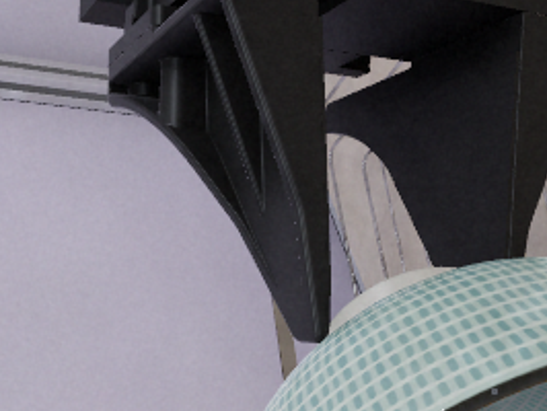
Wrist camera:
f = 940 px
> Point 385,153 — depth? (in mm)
Roughly 274 mm from the viewpoint.
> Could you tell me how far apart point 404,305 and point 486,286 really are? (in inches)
Looks like 0.5 in.
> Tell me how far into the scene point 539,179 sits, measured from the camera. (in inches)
The depth is 8.8 in.
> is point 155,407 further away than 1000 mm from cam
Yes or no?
No
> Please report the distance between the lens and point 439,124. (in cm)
Estimated at 25.1 cm.
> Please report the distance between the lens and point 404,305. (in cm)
15.5 cm, roughly.
